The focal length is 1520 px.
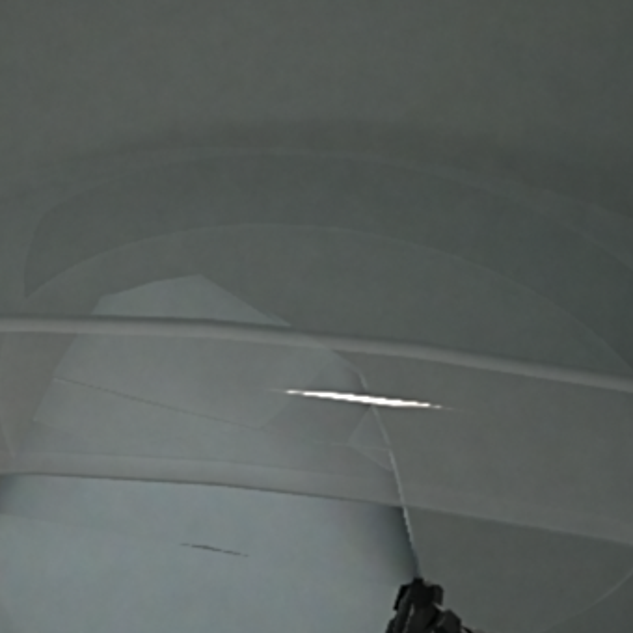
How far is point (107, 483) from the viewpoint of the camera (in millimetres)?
114

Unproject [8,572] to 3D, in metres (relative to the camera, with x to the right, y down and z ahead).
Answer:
(-0.023, 0.019, 0.113)

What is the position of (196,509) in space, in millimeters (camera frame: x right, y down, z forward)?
(-9, 14, 114)

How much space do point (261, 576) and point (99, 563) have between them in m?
0.01

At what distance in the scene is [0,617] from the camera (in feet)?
0.37

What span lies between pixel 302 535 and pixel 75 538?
1.7 cm

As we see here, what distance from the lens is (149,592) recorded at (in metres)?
0.12

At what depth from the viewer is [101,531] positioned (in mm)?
115

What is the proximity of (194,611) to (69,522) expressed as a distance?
0.01m

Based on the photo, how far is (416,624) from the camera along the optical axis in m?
0.09

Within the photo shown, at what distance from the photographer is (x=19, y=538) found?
4.46 inches

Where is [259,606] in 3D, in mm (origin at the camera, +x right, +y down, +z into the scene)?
(-4, 22, 115)

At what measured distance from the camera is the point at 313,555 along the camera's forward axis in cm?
11.4

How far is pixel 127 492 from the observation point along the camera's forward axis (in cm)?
11.4

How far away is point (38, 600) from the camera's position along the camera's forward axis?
0.372ft
